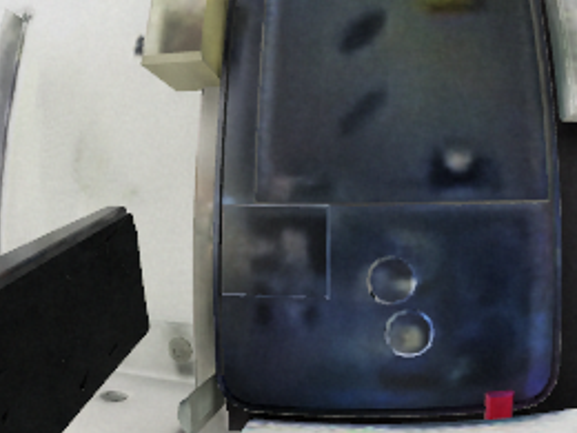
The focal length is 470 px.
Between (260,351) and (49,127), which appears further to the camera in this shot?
(49,127)

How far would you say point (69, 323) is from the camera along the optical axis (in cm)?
6.2

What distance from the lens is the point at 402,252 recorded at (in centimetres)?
9.3

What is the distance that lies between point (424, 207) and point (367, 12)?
45 mm

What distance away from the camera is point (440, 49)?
93mm

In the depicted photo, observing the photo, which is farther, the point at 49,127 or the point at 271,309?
the point at 49,127

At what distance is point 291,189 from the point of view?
9.7cm

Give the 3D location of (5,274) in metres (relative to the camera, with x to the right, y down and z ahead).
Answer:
(-0.036, 0.008, 0.052)

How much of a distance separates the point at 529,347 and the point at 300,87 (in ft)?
0.25

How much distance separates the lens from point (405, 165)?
9.3 cm

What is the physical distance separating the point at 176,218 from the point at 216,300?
113 mm

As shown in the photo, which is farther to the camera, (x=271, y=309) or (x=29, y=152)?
(x=29, y=152)

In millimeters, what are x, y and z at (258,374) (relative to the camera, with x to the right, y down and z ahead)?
(-7, 34, 98)

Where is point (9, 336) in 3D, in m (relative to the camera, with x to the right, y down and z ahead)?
(-0.035, 0.015, 0.050)

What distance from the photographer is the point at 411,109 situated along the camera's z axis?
93 mm

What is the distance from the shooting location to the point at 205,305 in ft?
0.35

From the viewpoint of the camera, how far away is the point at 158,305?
20.6cm

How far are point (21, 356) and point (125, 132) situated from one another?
0.18 m

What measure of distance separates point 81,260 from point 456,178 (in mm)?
72

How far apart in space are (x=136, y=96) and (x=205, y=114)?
12.0 centimetres

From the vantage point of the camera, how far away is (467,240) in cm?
9.1
